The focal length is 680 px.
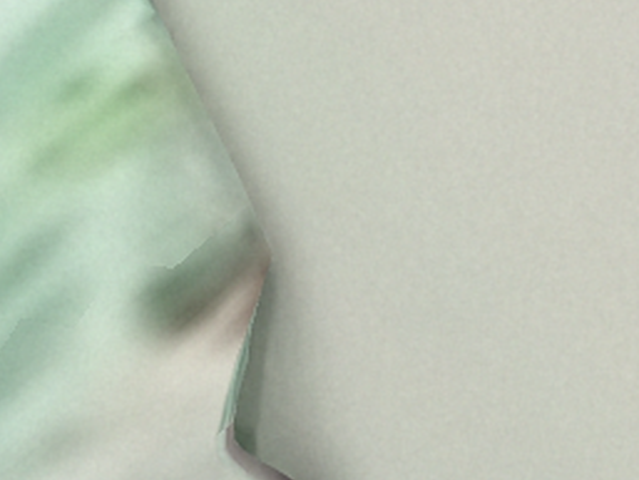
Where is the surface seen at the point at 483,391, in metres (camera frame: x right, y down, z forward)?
(0.016, 0.014, 0.074)

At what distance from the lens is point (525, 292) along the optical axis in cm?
6.6

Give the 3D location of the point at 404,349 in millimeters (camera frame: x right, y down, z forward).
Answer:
(9, 11, 81)

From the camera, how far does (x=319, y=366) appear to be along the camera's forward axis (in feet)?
0.316

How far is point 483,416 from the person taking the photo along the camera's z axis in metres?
0.075

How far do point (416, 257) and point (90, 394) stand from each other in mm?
37

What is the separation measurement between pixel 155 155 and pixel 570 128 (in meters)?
0.053

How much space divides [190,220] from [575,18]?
2.09 inches

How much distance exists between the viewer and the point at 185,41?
3.88 inches

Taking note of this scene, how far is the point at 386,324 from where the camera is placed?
8.2 cm

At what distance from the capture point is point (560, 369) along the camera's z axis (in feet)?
0.215

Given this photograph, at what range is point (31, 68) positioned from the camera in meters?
0.084

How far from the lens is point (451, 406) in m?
0.078

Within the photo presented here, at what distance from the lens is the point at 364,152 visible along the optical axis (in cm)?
7.6

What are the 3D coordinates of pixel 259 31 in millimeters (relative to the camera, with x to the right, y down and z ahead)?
(-8, -27, 84)
